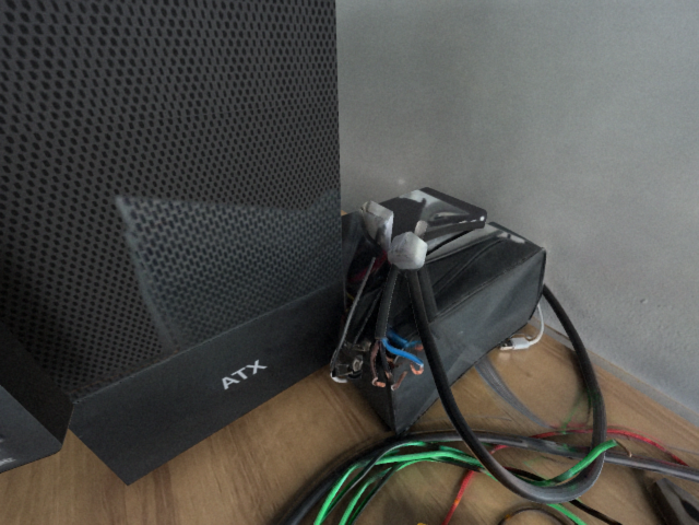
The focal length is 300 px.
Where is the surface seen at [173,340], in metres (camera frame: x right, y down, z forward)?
(-0.108, 0.048, 0.183)

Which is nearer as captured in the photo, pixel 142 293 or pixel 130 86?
pixel 130 86

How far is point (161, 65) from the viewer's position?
121mm

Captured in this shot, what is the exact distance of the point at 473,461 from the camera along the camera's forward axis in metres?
0.227

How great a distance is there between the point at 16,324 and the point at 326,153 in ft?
0.565

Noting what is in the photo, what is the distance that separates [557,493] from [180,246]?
10.59 inches

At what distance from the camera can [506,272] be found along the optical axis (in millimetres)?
262

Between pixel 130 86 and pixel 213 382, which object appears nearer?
pixel 130 86

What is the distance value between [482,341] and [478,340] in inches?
0.39

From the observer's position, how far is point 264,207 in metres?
0.178

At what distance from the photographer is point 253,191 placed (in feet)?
0.556

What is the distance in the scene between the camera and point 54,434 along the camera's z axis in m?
0.106

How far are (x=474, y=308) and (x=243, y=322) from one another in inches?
7.47

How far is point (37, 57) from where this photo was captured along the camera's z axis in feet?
0.332

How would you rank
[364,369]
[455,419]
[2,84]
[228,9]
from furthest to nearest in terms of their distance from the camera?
1. [364,369]
2. [455,419]
3. [228,9]
4. [2,84]

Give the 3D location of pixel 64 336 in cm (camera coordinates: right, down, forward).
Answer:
(-13.9, 3.6, 14.6)

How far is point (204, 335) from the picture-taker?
7.68 inches

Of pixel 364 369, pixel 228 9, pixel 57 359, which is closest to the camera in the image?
pixel 228 9

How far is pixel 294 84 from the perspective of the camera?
0.510 feet

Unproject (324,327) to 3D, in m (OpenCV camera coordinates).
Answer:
(-0.022, 0.058, 0.268)

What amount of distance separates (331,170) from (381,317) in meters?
0.106

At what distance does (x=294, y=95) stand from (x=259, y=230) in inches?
3.05

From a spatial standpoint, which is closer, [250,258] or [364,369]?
[250,258]
